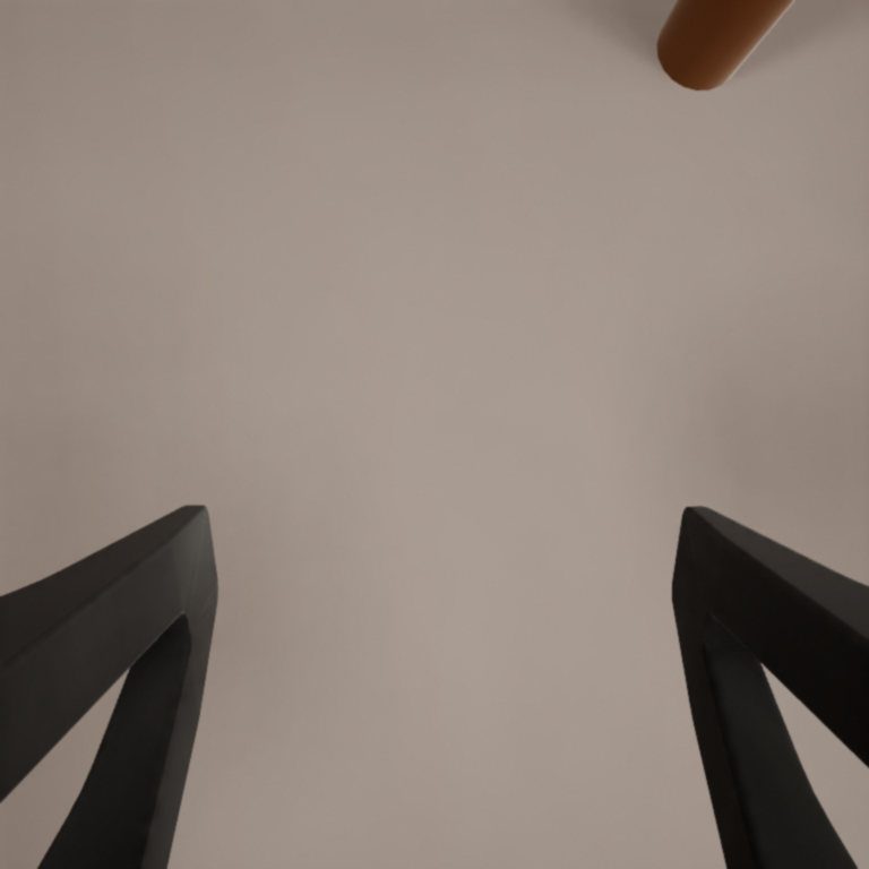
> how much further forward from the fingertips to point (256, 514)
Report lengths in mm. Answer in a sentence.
The approach depth from the fingertips to point (256, 514) is about 178 millimeters.
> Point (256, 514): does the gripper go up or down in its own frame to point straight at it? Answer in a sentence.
For pointing at point (256, 514), the required vertical shift in the gripper's frame is down.
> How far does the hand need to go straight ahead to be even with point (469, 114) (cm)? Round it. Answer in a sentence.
The fingertips would draw level with point (469, 114) after a forward move of 27 centimeters.
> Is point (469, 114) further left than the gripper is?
no
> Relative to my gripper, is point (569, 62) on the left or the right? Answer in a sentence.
Measured against the claw, point (569, 62) lies right.
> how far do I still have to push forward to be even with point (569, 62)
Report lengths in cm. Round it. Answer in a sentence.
Measured along the approach axis, the fingertips are short of point (569, 62) by 28 centimeters.
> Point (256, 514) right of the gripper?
no
